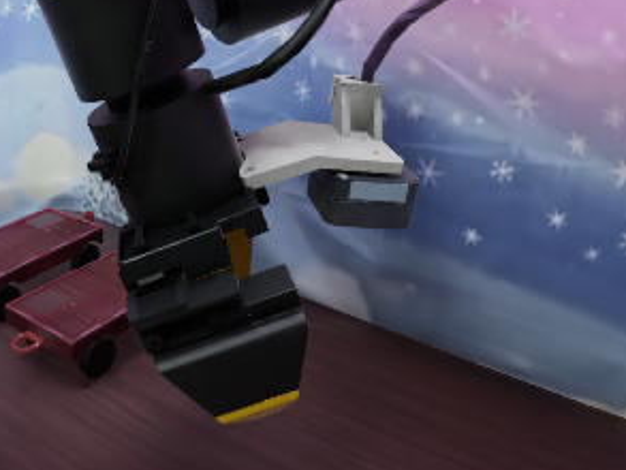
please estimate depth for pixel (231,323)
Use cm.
24.3cm.

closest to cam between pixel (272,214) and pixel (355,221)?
Pixel (355,221).

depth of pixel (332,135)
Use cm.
29.5cm.

